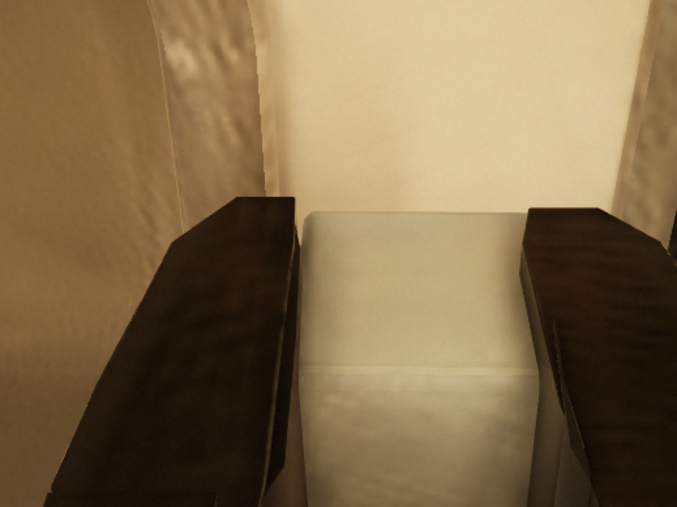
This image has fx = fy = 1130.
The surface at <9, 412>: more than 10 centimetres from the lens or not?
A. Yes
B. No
A. Yes
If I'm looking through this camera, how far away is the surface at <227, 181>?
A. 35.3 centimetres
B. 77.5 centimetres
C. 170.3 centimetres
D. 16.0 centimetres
D. 16.0 centimetres
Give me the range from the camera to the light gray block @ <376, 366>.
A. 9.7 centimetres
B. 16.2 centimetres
A. 9.7 centimetres
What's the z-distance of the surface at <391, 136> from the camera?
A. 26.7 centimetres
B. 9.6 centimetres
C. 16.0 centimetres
C. 16.0 centimetres
